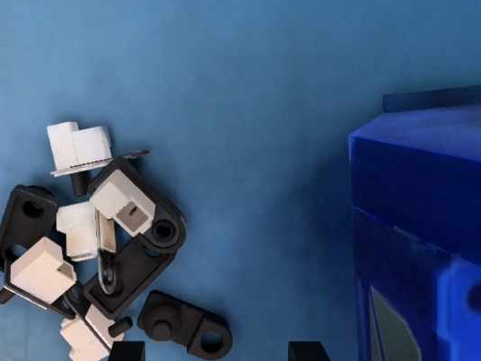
### How wide should I open the fingers to get around the black bracket seen at (166,308) in centimetres? Just the number.
2.1

### How long do you think the black bracket seen at (166,308) is in centimetres? Just the number.
4.7

### Could you tell me how long the white connector seen at (118,192) is in the real world in centimetres? Just the number.
4.6

### Range to the white connector seen at (118,192) in centimetres? Just the number.
14.1

### Measure the straight-line distance from the white connector seen at (118,192) to the black bracket seen at (166,308). Use centimetres. Just the number.
7.1

